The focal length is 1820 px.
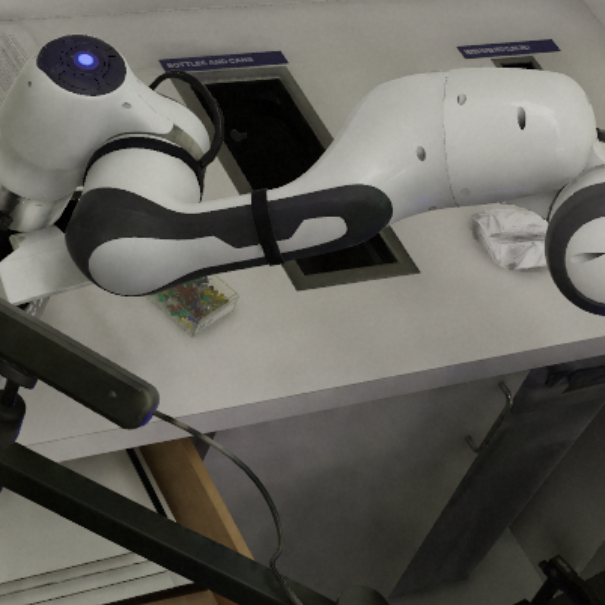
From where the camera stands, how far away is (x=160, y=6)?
2237 mm

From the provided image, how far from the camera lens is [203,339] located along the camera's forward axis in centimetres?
188.3

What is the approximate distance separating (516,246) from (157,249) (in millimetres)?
771

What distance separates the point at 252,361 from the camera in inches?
74.14

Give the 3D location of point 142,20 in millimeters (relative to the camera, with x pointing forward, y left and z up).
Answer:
(2217, 196, 345)

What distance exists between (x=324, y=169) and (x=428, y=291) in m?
0.641

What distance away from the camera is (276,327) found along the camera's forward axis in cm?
192.9

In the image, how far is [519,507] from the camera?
263.2 cm

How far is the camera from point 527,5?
2.521 m

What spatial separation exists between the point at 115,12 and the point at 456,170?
895 millimetres

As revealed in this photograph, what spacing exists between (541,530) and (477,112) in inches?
58.85

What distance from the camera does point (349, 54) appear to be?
230.7 cm

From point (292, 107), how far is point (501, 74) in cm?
82.5

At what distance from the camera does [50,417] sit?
68.69 inches

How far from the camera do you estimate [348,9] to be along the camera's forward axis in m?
2.375

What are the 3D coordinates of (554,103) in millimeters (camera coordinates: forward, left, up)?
(1407, -194, 154)

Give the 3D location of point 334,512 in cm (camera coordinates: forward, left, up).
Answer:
(217.9, -3.9, -25.1)
